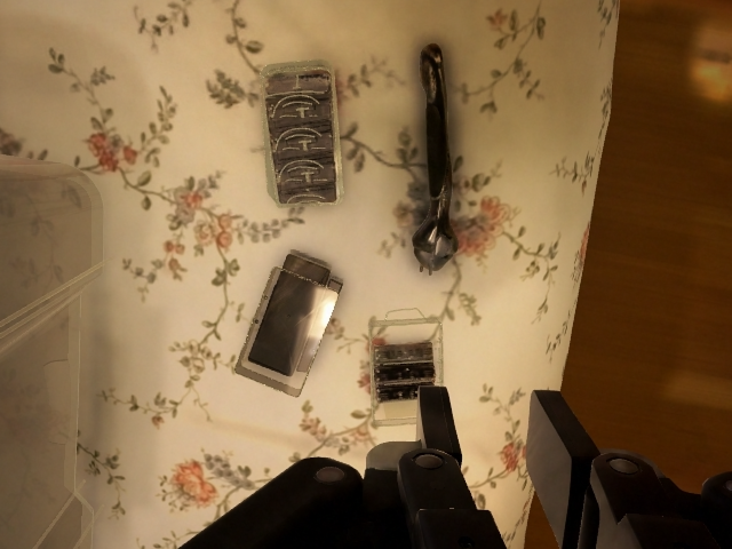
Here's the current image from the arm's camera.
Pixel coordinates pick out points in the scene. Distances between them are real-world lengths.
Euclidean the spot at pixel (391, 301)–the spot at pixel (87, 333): 8 inches
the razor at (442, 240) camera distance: 15 inches
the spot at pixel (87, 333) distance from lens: 17 inches
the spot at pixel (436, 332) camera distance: 16 inches
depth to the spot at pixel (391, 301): 16 inches
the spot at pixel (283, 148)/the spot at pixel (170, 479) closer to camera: the spot at pixel (283, 148)
